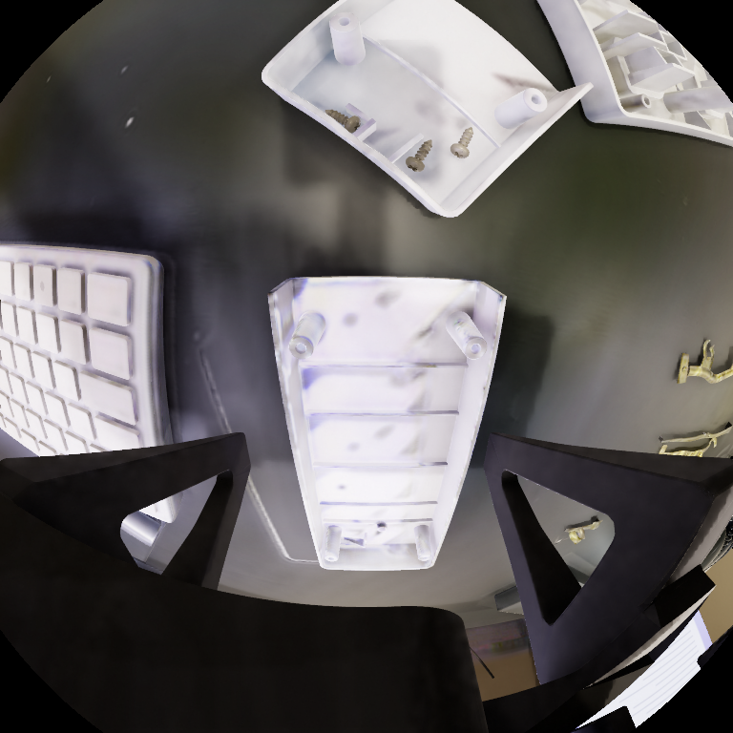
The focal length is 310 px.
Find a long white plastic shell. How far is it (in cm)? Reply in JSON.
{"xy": [357, 346], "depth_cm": 9.7}
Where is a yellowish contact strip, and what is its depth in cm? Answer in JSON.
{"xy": [708, 376], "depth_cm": 9.6}
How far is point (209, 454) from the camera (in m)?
0.071
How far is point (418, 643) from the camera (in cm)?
1.4
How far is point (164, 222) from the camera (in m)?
0.078
